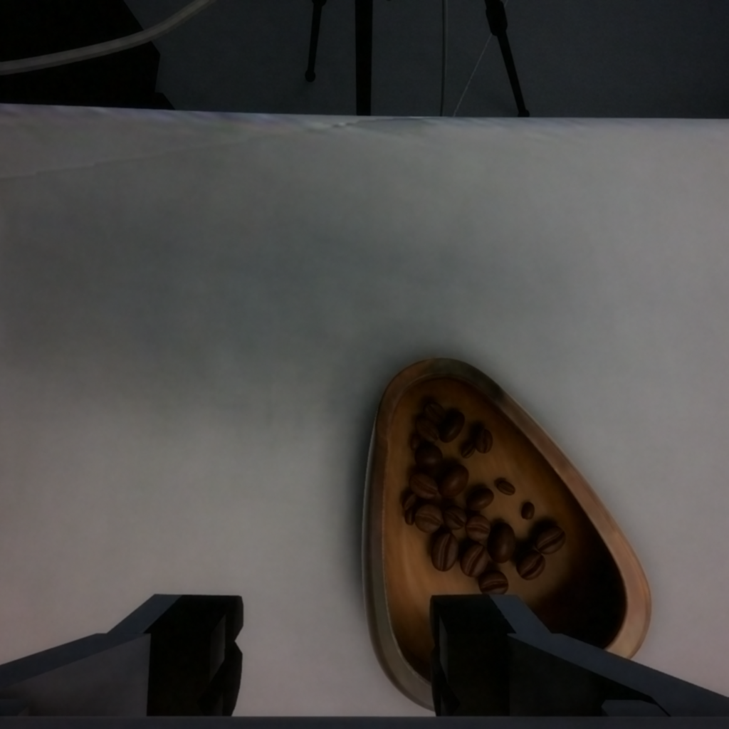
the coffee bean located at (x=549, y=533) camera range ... 13.4cm.
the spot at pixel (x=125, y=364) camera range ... 16.5cm.
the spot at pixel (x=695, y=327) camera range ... 14.7cm.
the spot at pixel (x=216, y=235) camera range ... 16.7cm.
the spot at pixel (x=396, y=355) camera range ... 15.5cm.
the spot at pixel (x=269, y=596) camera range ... 15.0cm.
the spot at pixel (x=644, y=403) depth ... 14.6cm.
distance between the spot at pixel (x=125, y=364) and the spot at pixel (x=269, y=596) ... 9.6cm.
